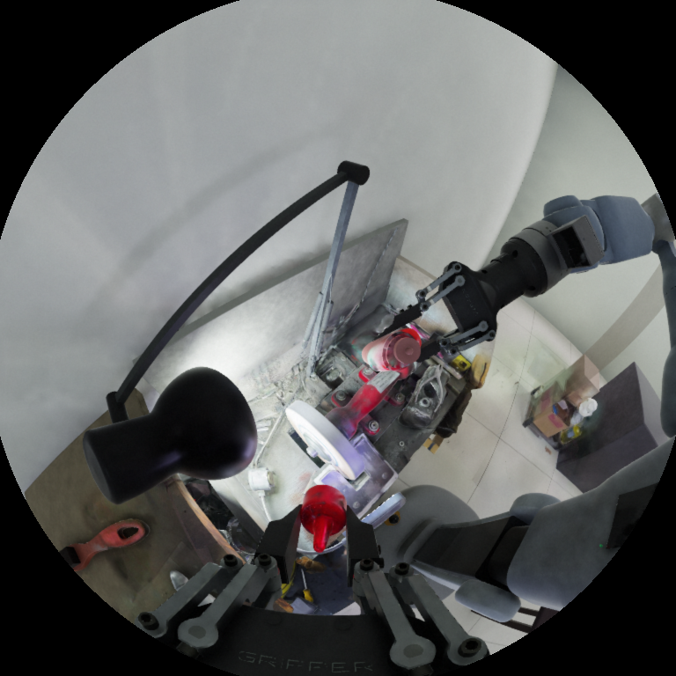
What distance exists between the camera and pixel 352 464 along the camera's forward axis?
269mm

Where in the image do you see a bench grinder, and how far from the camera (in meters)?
[312,428], 0.276 meters

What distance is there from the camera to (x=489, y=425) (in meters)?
1.283

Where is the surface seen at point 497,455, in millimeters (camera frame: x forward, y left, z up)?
(1160, -996, -733)

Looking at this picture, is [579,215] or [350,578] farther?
[579,215]

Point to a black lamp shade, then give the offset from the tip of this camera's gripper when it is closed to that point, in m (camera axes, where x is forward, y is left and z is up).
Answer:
(137,456), offset (-0.013, 0.130, 0.024)

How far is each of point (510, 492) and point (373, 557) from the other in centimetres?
164.3

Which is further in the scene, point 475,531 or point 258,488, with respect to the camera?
point 475,531

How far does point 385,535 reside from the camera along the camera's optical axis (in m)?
0.706

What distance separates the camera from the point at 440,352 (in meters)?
0.495

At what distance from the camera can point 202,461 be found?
168 millimetres

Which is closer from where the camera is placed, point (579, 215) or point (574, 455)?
point (579, 215)

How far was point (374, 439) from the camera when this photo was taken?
36.7 centimetres

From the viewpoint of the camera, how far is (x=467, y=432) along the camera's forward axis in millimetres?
1256

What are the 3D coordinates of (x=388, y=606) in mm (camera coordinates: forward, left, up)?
(36, -14, -75)

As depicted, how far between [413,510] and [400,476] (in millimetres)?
329

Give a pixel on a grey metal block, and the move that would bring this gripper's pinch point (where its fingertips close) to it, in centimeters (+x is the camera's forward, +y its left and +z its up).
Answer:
(414, 411), offset (25.3, -13.6, -1.7)

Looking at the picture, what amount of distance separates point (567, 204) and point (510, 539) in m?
0.549

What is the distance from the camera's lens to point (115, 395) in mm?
146

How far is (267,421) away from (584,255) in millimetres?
480
